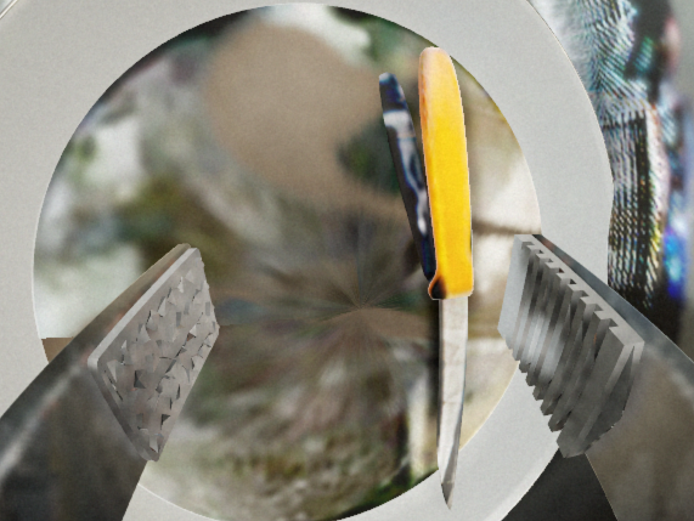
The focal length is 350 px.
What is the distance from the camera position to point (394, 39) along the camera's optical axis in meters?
0.115

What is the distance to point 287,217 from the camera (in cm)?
10.8

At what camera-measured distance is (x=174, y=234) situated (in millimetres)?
94

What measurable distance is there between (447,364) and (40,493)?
13.5cm

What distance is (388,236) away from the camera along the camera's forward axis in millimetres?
125

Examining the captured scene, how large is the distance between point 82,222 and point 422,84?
125 millimetres

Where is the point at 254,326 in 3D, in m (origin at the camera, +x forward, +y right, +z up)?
(0.108, -0.029, -0.021)

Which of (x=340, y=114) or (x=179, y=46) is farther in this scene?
(x=340, y=114)

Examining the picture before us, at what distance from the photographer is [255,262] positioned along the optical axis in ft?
0.346

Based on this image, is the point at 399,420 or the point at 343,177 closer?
the point at 343,177

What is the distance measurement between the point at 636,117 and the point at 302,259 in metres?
0.162

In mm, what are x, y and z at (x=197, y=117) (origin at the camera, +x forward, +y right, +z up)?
(92, -44, 42)

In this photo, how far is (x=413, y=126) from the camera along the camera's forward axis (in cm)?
12.4

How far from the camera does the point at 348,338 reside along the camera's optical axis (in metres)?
0.123

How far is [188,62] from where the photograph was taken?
0.287 ft

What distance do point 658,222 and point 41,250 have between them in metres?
0.233
